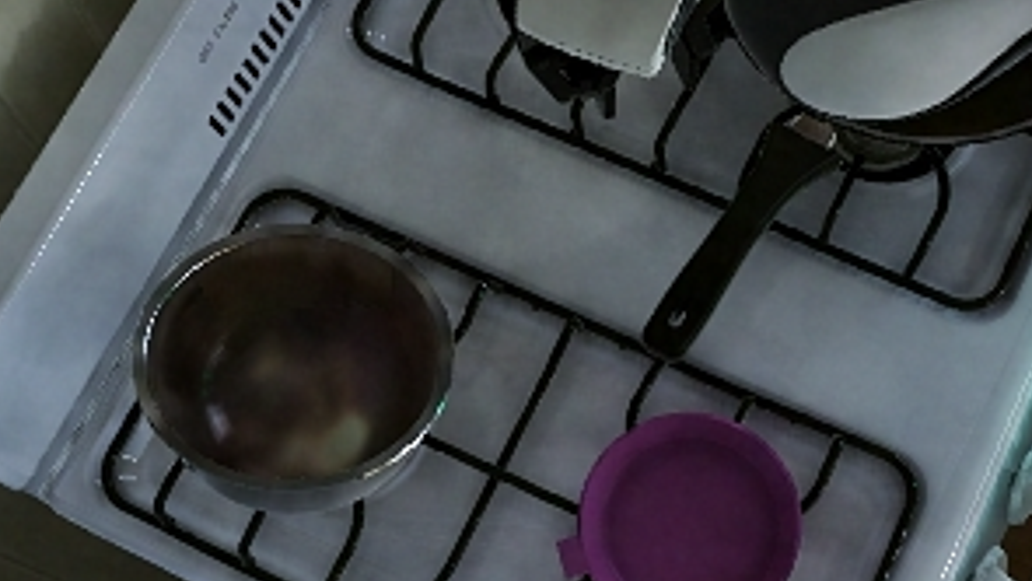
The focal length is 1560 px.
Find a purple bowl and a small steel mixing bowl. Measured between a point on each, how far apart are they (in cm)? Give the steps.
Purple bowl: at (704, 554), depth ≈ 89.8 cm
Small steel mixing bowl: at (313, 369), depth ≈ 95.5 cm
Offset in the image plane ≈ 25.6 cm
Depth offset = 95.5 - 89.8 = 5.7 cm
Total distance = sqrt(offset in the image plane^2 + depth offset^2) = sqrt(25.6^2 + 5.7^2) = 26.2 cm
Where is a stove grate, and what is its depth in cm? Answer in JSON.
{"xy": [369, 50], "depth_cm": 103.7}
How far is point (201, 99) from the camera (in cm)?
97.4
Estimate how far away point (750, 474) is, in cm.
90.5
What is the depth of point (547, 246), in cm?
99.0
